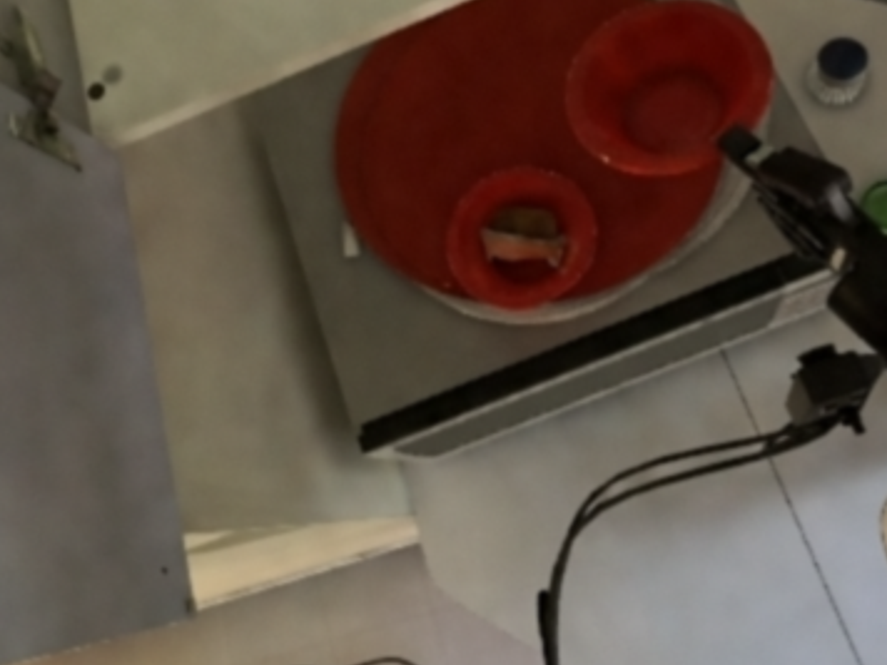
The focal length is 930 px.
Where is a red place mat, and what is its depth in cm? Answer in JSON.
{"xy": [377, 58], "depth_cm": 108.7}
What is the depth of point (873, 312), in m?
0.568
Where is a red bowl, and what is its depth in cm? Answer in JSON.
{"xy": [499, 295], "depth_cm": 91.0}
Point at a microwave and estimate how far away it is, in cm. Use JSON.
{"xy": [392, 339], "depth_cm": 99.5}
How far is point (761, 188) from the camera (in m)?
0.634
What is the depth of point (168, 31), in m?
0.707
